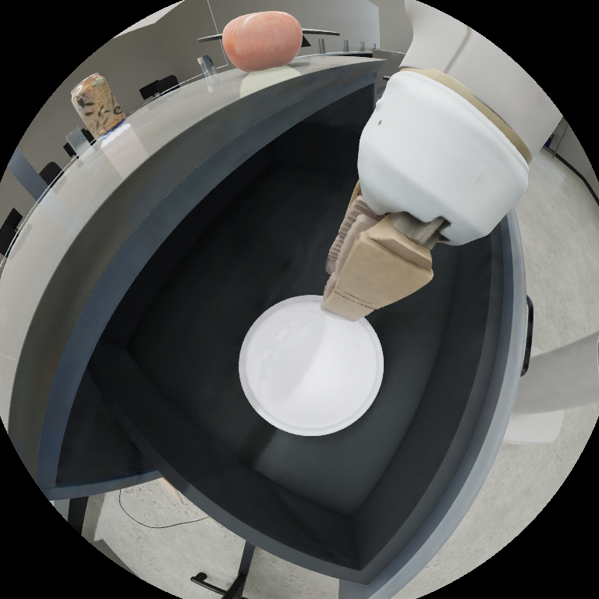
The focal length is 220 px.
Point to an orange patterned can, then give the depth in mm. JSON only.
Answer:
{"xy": [122, 121], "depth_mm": 194}

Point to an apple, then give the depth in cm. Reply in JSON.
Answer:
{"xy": [246, 58], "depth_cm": 11.3}

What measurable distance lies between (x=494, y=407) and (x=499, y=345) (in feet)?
0.18

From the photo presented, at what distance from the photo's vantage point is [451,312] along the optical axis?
0.24 metres

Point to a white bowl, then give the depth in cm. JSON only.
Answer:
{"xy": [342, 364], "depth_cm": 22.8}

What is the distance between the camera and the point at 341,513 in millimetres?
164

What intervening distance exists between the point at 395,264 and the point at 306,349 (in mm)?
164

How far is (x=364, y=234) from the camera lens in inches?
3.86

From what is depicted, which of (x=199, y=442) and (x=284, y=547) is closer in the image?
(x=284, y=547)

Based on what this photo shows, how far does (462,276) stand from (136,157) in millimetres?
336

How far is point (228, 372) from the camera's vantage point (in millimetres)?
255

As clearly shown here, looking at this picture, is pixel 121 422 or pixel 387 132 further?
pixel 121 422

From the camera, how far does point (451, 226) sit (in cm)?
7.1

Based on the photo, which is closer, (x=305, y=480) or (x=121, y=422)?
(x=121, y=422)

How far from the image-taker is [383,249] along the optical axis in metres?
0.10

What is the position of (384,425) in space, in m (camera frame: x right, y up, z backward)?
(0.094, -0.140, -0.206)

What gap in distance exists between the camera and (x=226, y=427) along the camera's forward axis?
22.5 cm

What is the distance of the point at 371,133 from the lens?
0.07 meters

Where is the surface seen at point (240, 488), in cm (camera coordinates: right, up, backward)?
(-5.4, -17.5, -14.7)

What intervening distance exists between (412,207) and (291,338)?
0.19 m
